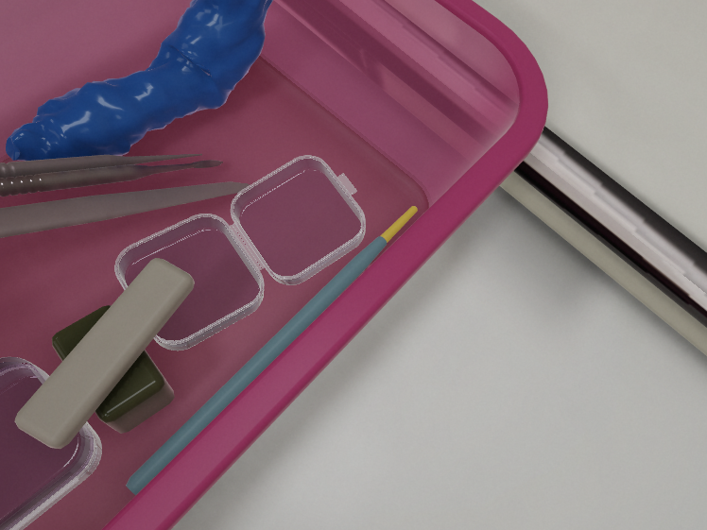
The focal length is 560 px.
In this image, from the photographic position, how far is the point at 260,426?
0.317 feet

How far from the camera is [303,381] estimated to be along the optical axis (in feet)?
0.33

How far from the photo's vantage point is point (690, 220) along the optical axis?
0.538 feet

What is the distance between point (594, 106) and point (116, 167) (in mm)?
143

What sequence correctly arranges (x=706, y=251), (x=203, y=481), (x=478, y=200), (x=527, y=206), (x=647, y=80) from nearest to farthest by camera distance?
(x=203, y=481) < (x=478, y=200) < (x=647, y=80) < (x=706, y=251) < (x=527, y=206)

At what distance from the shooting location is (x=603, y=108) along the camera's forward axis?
16.2 cm

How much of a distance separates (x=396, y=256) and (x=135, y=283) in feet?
0.23

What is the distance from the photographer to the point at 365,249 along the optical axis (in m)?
0.18

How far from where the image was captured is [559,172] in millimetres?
180

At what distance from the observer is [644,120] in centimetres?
15.5

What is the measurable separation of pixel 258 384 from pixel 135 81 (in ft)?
0.41

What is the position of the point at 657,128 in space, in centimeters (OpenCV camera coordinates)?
(8.7, -3.9, 15.3)

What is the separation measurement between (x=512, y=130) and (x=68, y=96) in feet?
0.44

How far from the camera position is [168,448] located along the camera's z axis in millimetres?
149

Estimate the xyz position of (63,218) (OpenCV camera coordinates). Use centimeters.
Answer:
(-7.4, -1.2, 14.8)

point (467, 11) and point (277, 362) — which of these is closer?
point (277, 362)

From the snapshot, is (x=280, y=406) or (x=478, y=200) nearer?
(x=280, y=406)
